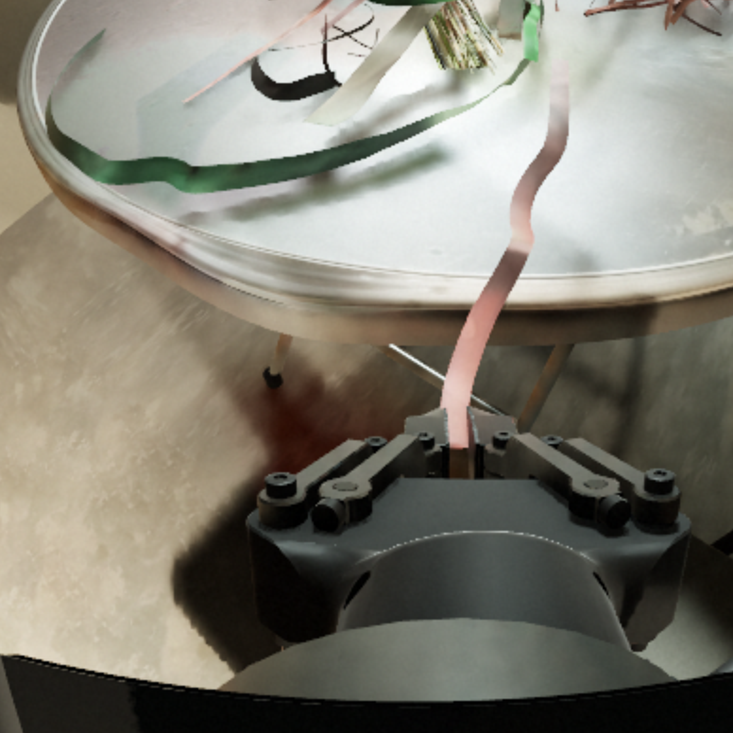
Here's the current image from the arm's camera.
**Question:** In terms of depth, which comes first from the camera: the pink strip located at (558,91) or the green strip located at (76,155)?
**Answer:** the pink strip

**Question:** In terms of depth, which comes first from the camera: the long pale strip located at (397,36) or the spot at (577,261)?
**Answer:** the spot at (577,261)

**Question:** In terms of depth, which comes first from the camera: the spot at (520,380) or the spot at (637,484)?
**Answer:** the spot at (637,484)

